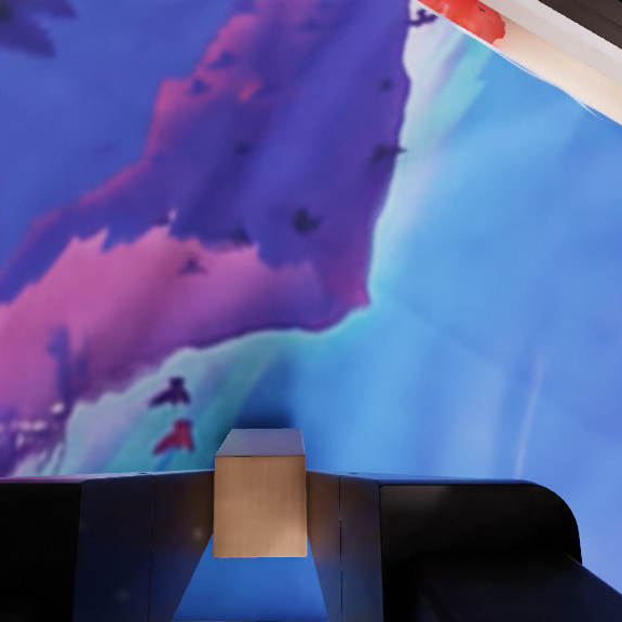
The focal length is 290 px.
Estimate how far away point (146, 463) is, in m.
0.130
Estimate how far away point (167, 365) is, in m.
0.134
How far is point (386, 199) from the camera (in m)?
0.144
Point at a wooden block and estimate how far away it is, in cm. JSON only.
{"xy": [248, 527], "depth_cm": 9.2}
